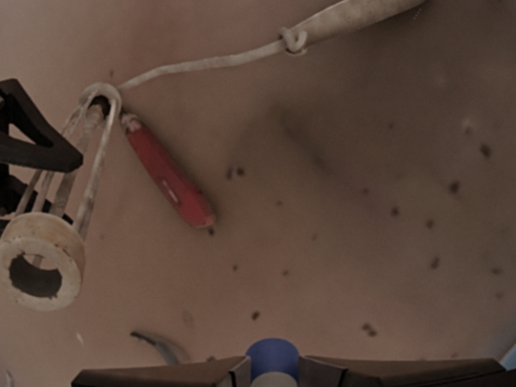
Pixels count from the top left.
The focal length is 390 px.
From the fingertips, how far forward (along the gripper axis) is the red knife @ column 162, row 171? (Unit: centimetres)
25.7 cm.
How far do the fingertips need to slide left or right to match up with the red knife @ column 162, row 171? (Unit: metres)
Left: 0.100 m.
